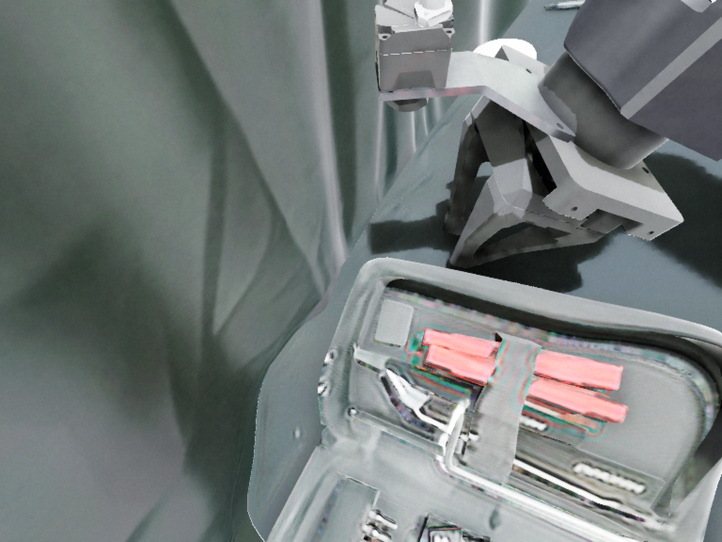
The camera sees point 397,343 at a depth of 182 millimeters.
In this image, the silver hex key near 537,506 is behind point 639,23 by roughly 43 millimeters.
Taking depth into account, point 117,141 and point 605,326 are 195 millimeters apart.
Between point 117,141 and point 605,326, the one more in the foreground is point 117,141.
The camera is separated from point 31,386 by 109 millimeters.
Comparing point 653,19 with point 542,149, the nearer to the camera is point 653,19.
